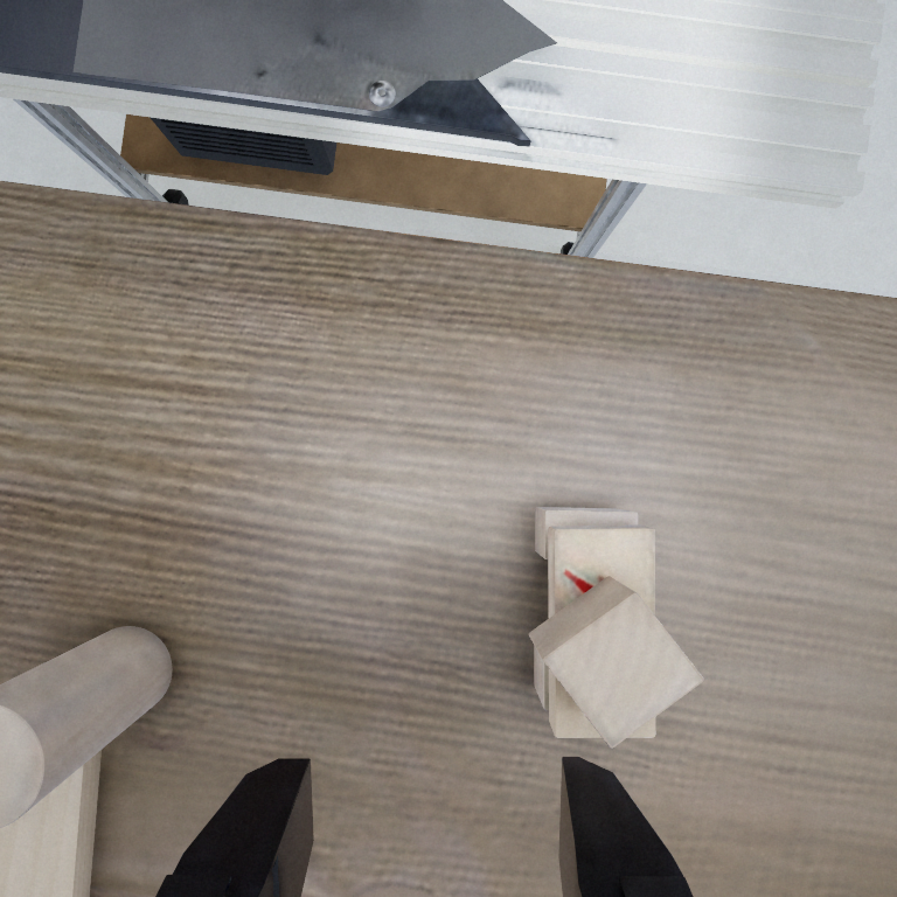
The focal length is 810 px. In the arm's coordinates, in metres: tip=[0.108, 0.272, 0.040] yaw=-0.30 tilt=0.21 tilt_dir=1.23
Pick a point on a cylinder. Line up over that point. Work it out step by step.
Cylinder: pixel (99, 696)
Where the gripper would land: (436, 673)
Offset right in the image ≈ -0.092 m
Offset up in the image ≈ 0.008 m, after correcting for the viewing angle (in raw pixels, the point is below the landing spot)
Image right, in the arm's axes = (cos(yaw), sin(yaw)) = (cos(-0.30), sin(-0.30)) = (0.955, -0.296)
Image up, in the arm's axes = (-sin(yaw), cos(yaw)) = (0.296, 0.955)
Move = offset right * image right + offset up * image up = -0.092 * (0.955, -0.296) + 0.008 * (0.296, 0.955) = (-0.085, 0.035) m
Goal = tip + move = (0.108, 0.272) + (-0.085, 0.035) = (0.023, 0.307) m
Distance to move = sqrt((-0.085)^2 + 0.035^2) = 0.092 m
Lined up before the move (within 0.02 m)? 0.092 >= 0.02, so no
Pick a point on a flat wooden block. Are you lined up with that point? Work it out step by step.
Flat wooden block: pixel (567, 568)
Where the gripper would land: (436, 673)
Offset right in the image ≈ 0.038 m
Offset up in the image ≈ 0.041 m
Image right, in the arm's axes = (cos(yaw), sin(yaw)) = (cos(-0.30), sin(-0.30)) = (0.955, -0.296)
Image up, in the arm's axes = (-sin(yaw), cos(yaw)) = (0.296, 0.955)
Move = offset right * image right + offset up * image up = 0.038 * (0.955, -0.296) + 0.041 * (0.296, 0.955) = (0.048, 0.028) m
Goal = tip + move = (0.108, 0.272) + (0.048, 0.028) = (0.156, 0.300) m
Distance to move = sqrt(0.048^2 + 0.028^2) = 0.056 m
Lined up (within 0.02 m)? 0.056 >= 0.02, so no
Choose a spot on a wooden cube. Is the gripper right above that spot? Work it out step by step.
Wooden cube: pixel (630, 672)
Where the gripper would land: (436, 673)
Offset right in the image ≈ 0.048 m
Offset up in the image ≈ 0.019 m
Image right, in the arm's axes = (cos(yaw), sin(yaw)) = (cos(-0.30), sin(-0.30)) = (0.955, -0.296)
Image up, in the arm's axes = (-sin(yaw), cos(yaw)) = (0.296, 0.955)
Move = offset right * image right + offset up * image up = 0.048 * (0.955, -0.296) + 0.019 * (0.296, 0.955) = (0.051, 0.004) m
Goal = tip + move = (0.108, 0.272) + (0.051, 0.004) = (0.159, 0.276) m
Distance to move = sqrt(0.051^2 + 0.004^2) = 0.051 m
Lined up (within 0.02 m)? 0.051 >= 0.02, so no
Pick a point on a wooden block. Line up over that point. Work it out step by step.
Wooden block: pixel (541, 517)
Where the gripper would land: (436, 673)
Offset right in the image ≈ 0.033 m
Offset up in the image ≈ 0.054 m
Image right, in the arm's axes = (cos(yaw), sin(yaw)) = (cos(-0.30), sin(-0.30)) = (0.955, -0.296)
Image up, in the arm's axes = (-sin(yaw), cos(yaw)) = (0.296, 0.955)
Move = offset right * image right + offset up * image up = 0.033 * (0.955, -0.296) + 0.054 * (0.296, 0.955) = (0.047, 0.042) m
Goal = tip + move = (0.108, 0.272) + (0.047, 0.042) = (0.155, 0.314) m
Distance to move = sqrt(0.047^2 + 0.042^2) = 0.063 m
Lined up before the move (within 0.02 m)? 0.063 >= 0.02, so no
